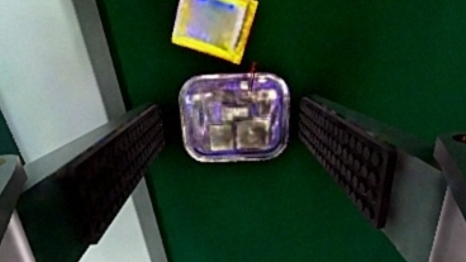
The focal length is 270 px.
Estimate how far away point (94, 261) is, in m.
0.139
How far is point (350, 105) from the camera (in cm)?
13.4
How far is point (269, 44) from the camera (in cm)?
12.3
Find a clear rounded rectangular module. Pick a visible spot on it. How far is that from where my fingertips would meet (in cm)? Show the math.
Where the fingertips would meet: at (230, 117), depth ≈ 13.3 cm
Clear rounded rectangular module: at (236, 105), depth ≈ 12.4 cm
Forward = object depth − fingertip depth = 12.4 − 13.3 = -0.9 cm
Right of the fingertips ≈ 0.2 cm
Down from the fingertips ≈ -0.5 cm
Total distance = √(forward² + right² + down²) = √((-0.9)² + 0.2² + (-0.5)²) = 1.0 cm
